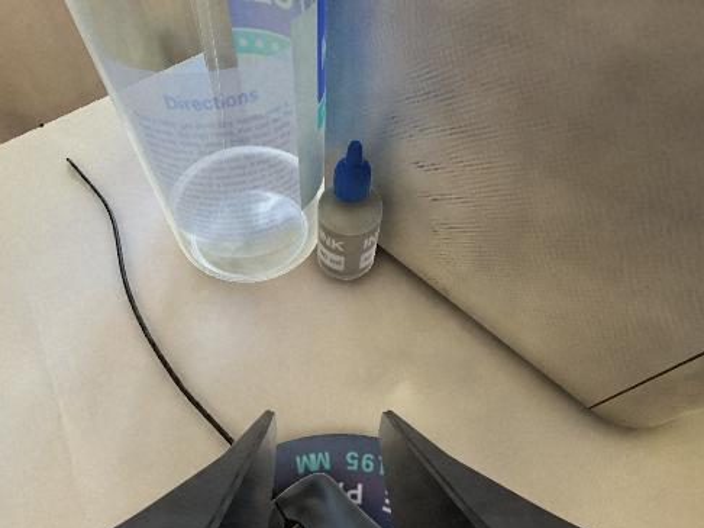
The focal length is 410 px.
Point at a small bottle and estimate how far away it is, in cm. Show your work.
Pixel: (351, 232)
Opposite edges: (317, 231), (377, 233)
Size in the image = sqrt((377 - 317)^2 + (233 - 231)^2) = 60 px
Actual size ≈ 3.4 cm
Distance = focal length * actual size / size in the image = 410 * 3.4 / 60 = 23.2 cm
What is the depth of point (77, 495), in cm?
19.9
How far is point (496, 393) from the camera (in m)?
0.221
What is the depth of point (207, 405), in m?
0.220
